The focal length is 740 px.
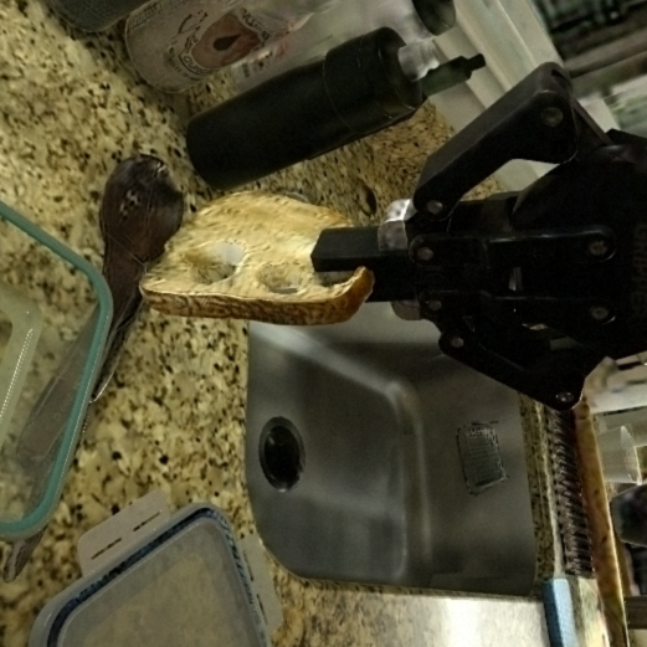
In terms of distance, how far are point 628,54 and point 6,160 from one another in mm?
770

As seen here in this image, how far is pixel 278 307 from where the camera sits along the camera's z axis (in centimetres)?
26.6

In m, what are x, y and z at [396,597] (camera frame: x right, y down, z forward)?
(0.074, 0.277, 0.753)

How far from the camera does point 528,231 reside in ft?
0.790

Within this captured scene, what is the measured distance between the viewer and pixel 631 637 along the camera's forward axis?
4.619 feet

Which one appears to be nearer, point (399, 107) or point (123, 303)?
point (123, 303)

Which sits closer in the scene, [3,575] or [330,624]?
[3,575]

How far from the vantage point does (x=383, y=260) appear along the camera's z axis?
266 millimetres

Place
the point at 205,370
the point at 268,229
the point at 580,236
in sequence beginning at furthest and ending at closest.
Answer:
the point at 205,370 → the point at 268,229 → the point at 580,236

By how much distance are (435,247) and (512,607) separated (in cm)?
85.9

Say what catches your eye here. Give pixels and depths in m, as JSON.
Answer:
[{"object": "black bottle", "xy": [266, 124], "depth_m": 0.587}, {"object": "container lid", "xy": [116, 609], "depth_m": 0.474}]

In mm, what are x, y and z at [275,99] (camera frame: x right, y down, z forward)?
(-38, -176, 580)

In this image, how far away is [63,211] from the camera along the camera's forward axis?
514 mm

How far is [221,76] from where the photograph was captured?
27.89 inches

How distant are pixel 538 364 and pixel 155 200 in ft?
1.256

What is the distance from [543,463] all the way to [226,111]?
861mm

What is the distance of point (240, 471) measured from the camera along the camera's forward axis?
1.978 ft

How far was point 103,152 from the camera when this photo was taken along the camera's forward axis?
0.558 metres
